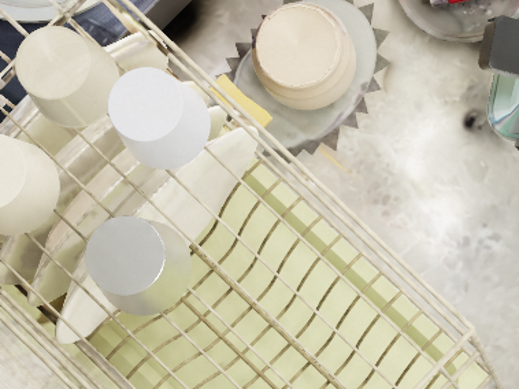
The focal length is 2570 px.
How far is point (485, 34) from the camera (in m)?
2.146
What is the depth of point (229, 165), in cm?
212.4
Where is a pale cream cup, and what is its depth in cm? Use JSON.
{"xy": [88, 74], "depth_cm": 185.7}
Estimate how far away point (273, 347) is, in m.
2.241
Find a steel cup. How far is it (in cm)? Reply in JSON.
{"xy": [136, 285], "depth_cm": 183.5}
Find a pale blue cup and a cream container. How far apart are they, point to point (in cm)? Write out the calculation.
Pale blue cup: pixel (170, 121), depth ≈ 184.3 cm
Cream container: pixel (314, 66), depth ≈ 230.4 cm
Gap in the image plane ≈ 8.6 cm
Depth gap = 230.4 − 184.3 = 46.1 cm
Straight-line distance = √(gap in the image plane² + depth gap²) = √(8.6² + 46.1²) = 46.9 cm
